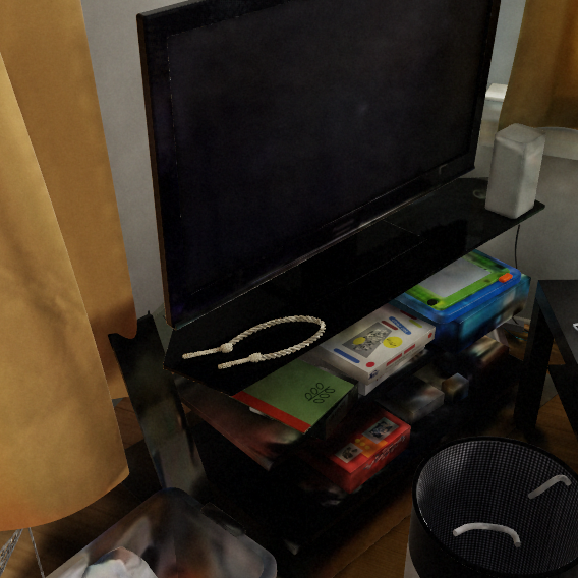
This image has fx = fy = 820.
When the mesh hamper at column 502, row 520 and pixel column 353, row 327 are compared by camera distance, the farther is pixel column 353, row 327.
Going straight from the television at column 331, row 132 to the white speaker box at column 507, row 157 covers 0.56 m.
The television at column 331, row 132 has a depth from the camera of 1.72 m.
